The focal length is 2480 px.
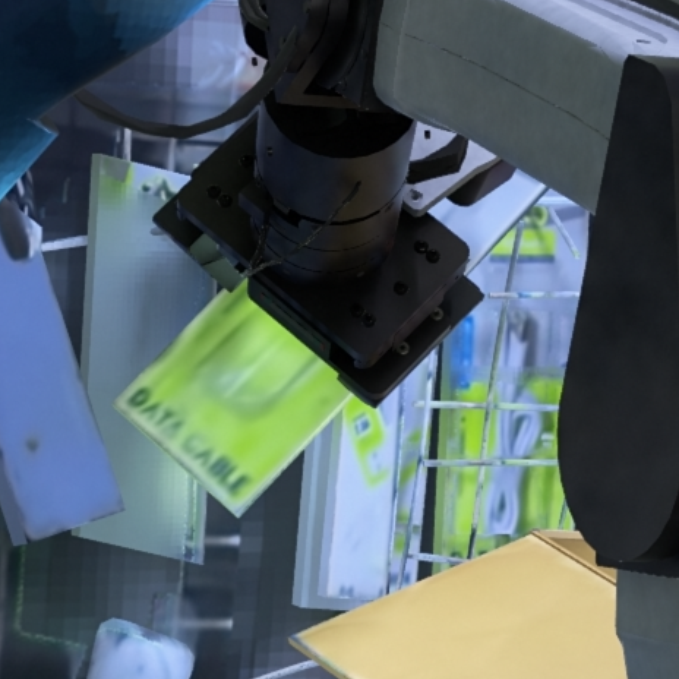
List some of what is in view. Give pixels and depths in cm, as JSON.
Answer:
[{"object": "wire grid", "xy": [490, 404], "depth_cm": 129.4}, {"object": "blue phone case", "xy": [56, 455], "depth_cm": 112.3}]

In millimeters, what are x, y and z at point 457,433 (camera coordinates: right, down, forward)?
(63, 51, 1331)

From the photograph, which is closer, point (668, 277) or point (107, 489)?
point (668, 277)

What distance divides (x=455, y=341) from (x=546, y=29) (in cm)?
62.3

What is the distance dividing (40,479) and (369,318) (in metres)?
0.227

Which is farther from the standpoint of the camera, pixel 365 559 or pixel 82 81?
pixel 365 559

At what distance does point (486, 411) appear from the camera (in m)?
1.295

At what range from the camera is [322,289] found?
958 mm

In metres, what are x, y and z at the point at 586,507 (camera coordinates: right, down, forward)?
(0.063, 0.043, 0.637)

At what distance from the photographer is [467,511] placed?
1.336 metres

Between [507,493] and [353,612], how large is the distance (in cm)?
33.7

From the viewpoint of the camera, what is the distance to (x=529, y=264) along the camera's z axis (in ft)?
4.411

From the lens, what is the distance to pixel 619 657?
0.919m

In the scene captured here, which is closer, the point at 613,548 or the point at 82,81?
the point at 613,548

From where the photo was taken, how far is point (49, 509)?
3.654ft

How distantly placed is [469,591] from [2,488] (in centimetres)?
22.5

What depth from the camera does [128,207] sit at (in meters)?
1.258

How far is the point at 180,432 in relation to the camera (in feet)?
3.393
